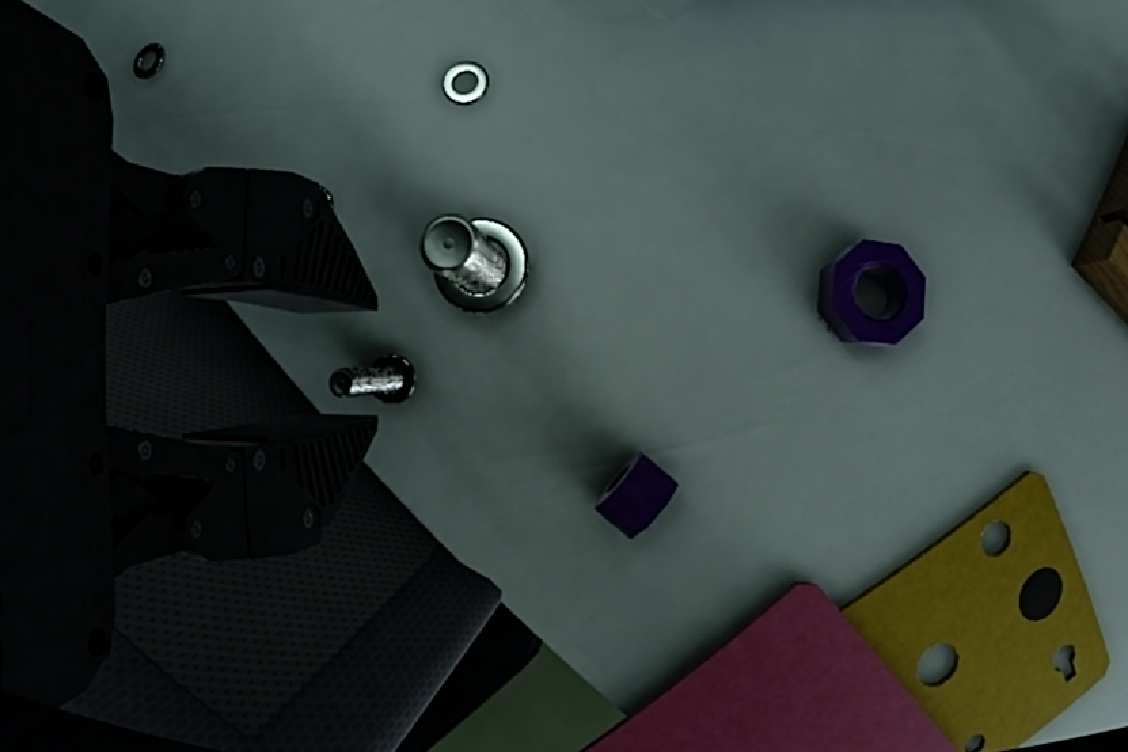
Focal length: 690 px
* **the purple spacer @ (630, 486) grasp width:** 1 inch
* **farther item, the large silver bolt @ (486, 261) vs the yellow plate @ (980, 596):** the yellow plate
